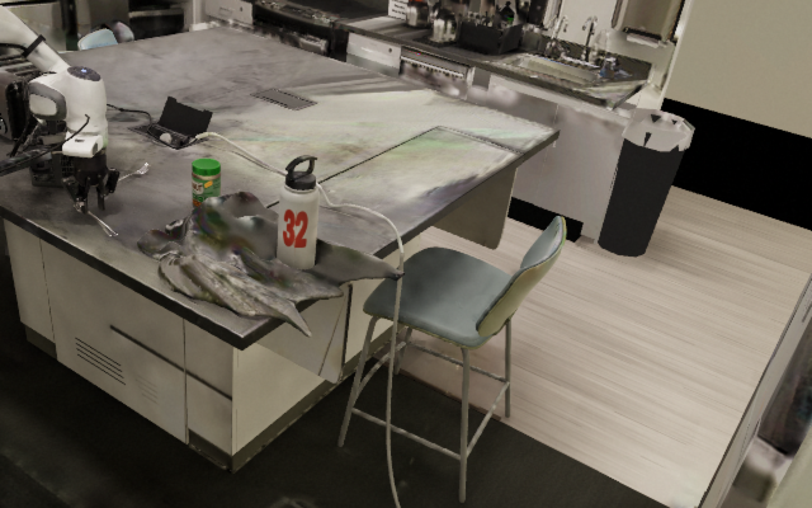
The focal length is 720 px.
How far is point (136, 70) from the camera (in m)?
2.829
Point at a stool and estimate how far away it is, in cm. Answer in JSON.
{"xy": [484, 297], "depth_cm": 236.6}
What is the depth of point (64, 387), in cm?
262.6
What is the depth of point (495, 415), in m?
2.790
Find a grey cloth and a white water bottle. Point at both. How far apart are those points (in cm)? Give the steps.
Grey cloth: at (223, 267), depth: about 161.4 cm
White water bottle: at (291, 250), depth: about 167.5 cm
Offset in the image plane: about 14.6 cm
Depth offset = 167.5 - 161.4 = 6.1 cm
Distance = sqrt(offset in the image plane^2 + depth offset^2) = sqrt(14.6^2 + 6.1^2) = 15.8 cm
